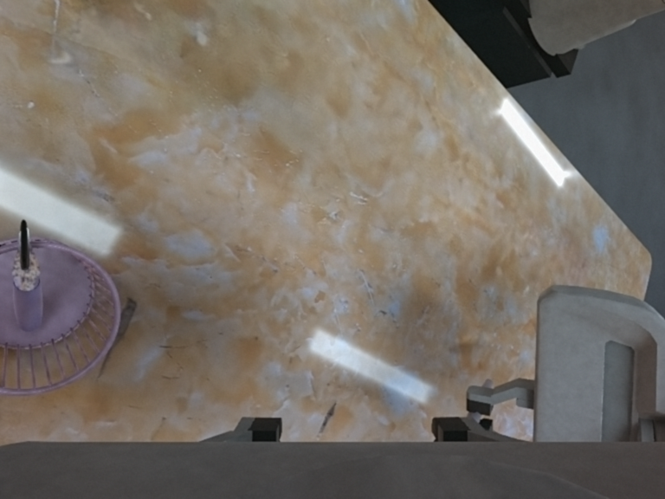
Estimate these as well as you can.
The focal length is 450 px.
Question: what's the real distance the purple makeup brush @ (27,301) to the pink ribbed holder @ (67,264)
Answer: Approximately 7.5 centimetres.

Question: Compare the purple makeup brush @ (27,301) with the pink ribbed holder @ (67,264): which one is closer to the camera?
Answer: The purple makeup brush.

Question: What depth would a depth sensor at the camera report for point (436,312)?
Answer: Approximately 55.2 centimetres.

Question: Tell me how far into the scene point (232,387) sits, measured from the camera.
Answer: Approximately 39.9 centimetres.

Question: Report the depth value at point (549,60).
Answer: Approximately 65.6 centimetres.

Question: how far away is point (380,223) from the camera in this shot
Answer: Approximately 49.0 centimetres.

